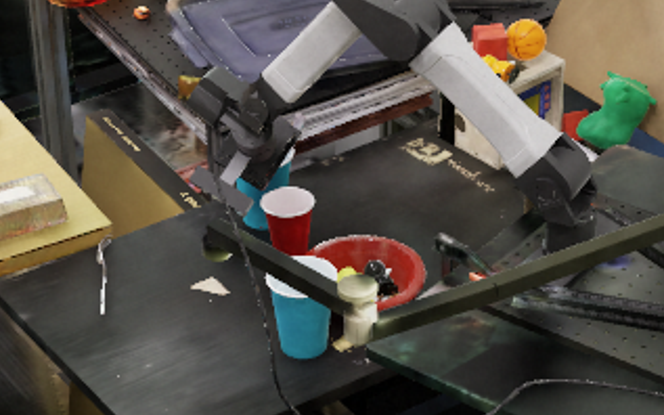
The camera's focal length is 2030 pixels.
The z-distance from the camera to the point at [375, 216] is 3.04m.
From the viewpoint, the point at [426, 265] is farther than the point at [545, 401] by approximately 0.57m.
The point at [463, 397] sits 2.38m from the camera.
